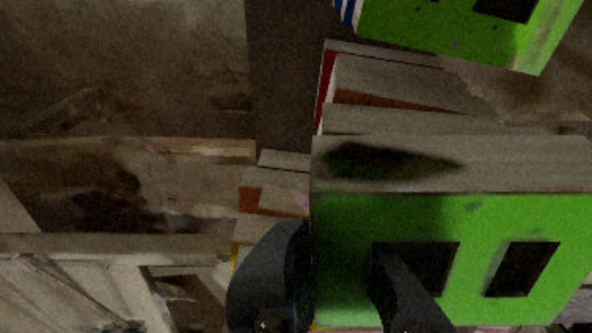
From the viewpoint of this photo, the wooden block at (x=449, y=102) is 21.0 cm away.
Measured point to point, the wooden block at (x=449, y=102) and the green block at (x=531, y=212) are 12.4 cm apart.
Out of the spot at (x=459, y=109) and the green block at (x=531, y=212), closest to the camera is the green block at (x=531, y=212).
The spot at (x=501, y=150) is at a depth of 11.9 cm.
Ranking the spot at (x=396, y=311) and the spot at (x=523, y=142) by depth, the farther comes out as the spot at (x=523, y=142).
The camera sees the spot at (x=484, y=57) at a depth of 18.0 cm.
